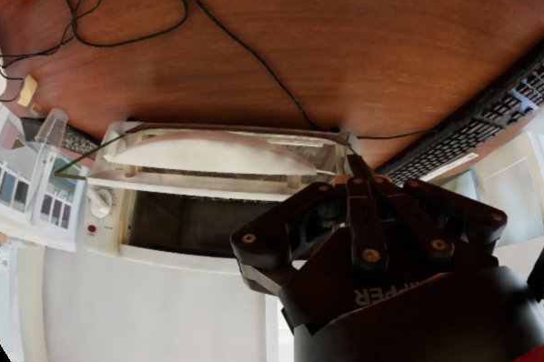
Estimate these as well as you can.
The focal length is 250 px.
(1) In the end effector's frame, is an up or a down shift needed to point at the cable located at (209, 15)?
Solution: up
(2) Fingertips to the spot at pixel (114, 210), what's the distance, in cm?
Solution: 28.0
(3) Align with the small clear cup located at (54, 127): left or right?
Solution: left
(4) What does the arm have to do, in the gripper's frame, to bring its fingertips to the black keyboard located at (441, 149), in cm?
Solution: right by 20.0 / down by 5.9 / forward by 19.4
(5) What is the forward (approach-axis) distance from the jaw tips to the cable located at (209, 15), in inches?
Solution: 2.2
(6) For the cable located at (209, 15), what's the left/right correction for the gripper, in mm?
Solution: left by 114
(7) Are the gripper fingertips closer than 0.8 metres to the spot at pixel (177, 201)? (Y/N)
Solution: Y.
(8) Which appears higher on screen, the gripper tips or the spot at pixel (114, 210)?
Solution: The gripper tips.
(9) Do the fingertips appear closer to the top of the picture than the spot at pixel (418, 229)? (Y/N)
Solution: Y.
